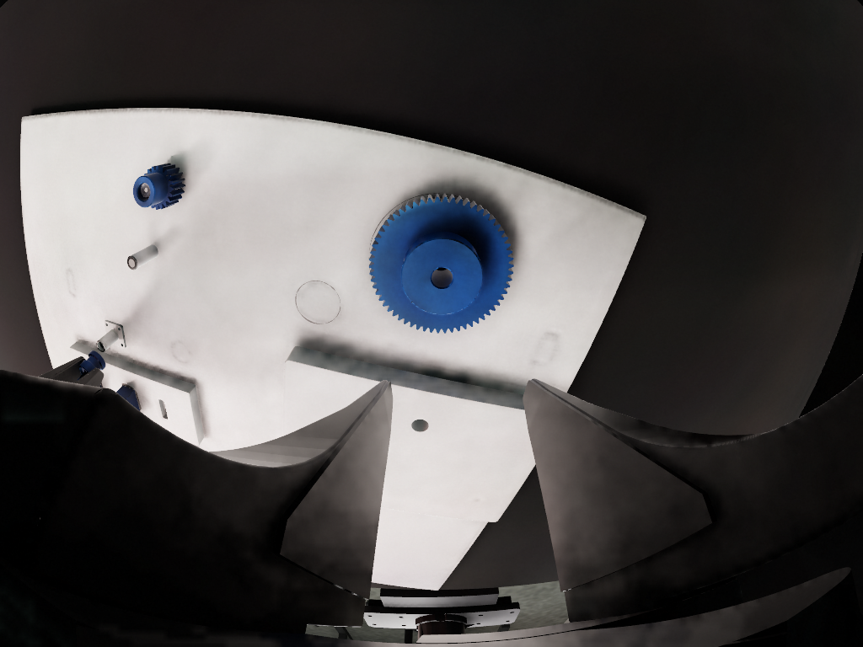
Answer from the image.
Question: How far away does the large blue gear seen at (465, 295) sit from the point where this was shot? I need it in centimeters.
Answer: About 15.4cm from the camera.

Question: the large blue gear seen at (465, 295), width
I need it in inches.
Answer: I'd estimate 2.4in.

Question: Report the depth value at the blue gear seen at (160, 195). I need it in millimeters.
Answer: I'd say 135mm.

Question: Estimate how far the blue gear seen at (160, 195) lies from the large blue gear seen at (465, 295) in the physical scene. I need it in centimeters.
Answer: They're about 14.6cm apart.

